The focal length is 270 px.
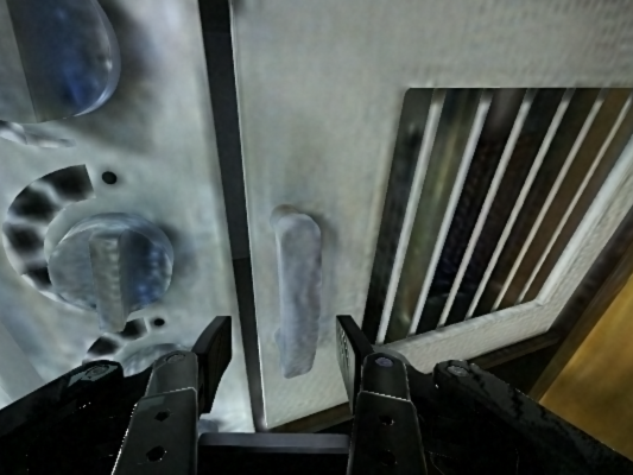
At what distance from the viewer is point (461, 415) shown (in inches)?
2.87

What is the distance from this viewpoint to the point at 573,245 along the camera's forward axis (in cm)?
25.9

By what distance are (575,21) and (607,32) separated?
0.026 metres

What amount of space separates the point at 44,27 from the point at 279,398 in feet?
0.729

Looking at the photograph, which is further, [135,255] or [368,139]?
[368,139]

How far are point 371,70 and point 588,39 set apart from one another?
12.1 centimetres

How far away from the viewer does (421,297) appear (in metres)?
0.218

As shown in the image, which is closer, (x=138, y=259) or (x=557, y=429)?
(x=557, y=429)

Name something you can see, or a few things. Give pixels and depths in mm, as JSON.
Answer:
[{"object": "hob knob", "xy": [127, 258], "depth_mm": 92}]

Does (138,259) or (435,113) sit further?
(435,113)

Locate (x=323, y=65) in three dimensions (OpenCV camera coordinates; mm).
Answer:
(2, -65, 103)

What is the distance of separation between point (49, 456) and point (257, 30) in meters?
0.133

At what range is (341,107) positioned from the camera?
11.4cm

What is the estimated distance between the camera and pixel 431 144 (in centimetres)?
15.1

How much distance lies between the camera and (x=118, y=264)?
0.083 m

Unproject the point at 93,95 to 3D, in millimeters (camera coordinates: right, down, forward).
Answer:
(-62, -39, 70)

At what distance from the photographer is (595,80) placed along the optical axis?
163mm

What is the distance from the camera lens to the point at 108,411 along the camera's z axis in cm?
6.6
